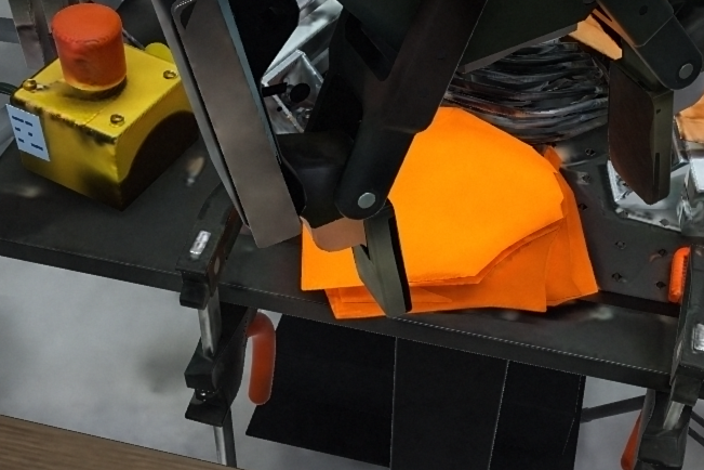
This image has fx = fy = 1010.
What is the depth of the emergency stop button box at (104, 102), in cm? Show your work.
Physical size ≈ 9.6 cm
Edge pixels: (42, 176), (148, 52)
Size in the image = sqrt((148 - 42)^2 + (176 - 52)^2) = 163 px
Distance from the camera = focal length * physical size / size in the image = 1010 * 9.6 / 163 = 59.5 cm
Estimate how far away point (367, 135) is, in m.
0.214
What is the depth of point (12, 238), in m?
0.571
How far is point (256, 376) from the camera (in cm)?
70.6
